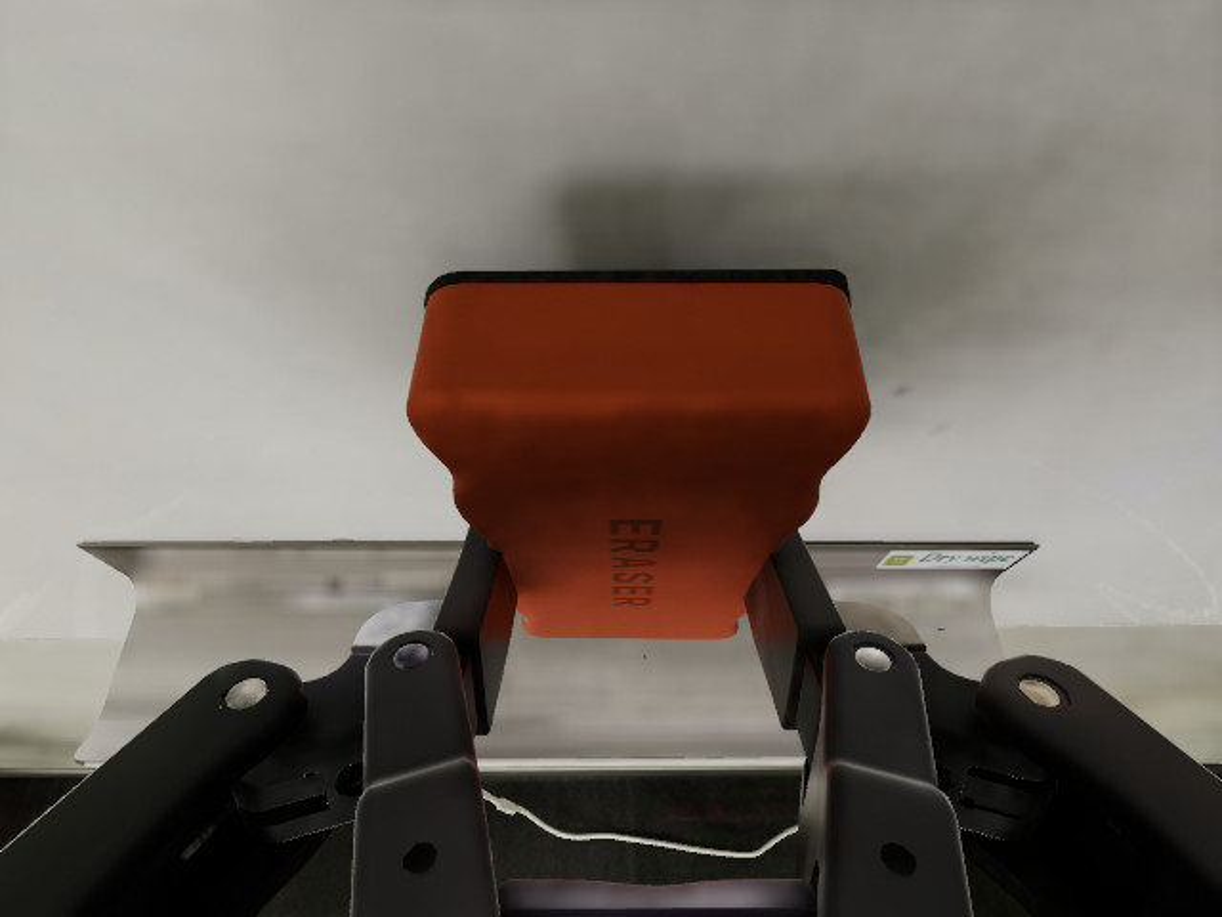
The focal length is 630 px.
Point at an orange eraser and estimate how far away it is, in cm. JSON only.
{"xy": [619, 392], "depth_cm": 7.1}
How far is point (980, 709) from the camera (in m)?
0.080
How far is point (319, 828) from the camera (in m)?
0.083
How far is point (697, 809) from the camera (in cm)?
100.6
